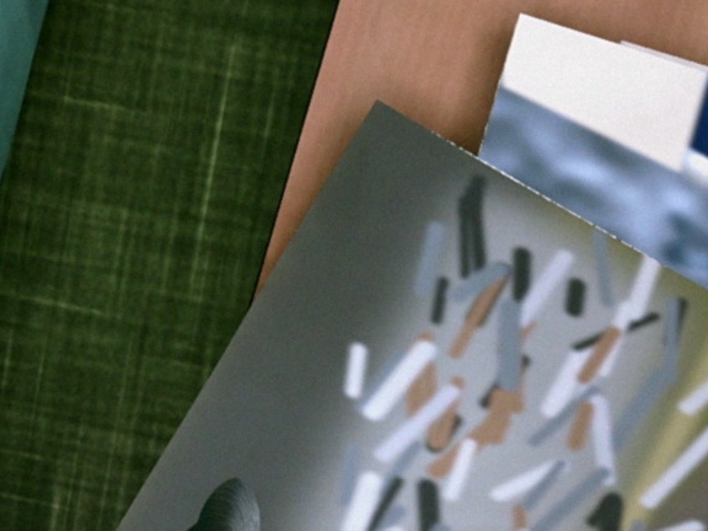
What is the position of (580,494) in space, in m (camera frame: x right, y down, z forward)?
(0.052, 0.053, 0.237)

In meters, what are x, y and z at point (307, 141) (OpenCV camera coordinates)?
(-0.011, -0.031, 0.251)

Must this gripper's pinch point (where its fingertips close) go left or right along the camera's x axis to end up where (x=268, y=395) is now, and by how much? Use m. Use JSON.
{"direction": "left", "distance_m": 0.046}

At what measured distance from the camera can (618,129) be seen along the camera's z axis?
23.6 centimetres

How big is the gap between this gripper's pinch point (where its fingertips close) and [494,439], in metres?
0.082

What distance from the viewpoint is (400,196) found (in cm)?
23.4

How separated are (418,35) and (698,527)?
13.3cm

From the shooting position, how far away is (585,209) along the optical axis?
0.237 m

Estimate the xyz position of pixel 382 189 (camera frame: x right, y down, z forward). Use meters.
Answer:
(0.007, -0.017, 0.234)

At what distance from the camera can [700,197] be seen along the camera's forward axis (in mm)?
236

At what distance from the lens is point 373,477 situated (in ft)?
0.782

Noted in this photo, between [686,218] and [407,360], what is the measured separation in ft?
0.236

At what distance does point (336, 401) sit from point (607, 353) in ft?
0.207

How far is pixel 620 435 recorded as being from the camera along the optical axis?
236mm

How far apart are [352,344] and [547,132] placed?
6.7 cm

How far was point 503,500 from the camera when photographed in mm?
237

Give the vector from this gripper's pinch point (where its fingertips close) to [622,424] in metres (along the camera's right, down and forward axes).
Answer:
(0.035, -0.007, 0.081)

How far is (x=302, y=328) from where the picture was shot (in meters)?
0.237

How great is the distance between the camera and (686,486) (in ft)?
0.773

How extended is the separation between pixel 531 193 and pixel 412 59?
0.046 meters

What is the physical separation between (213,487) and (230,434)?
0.013 meters
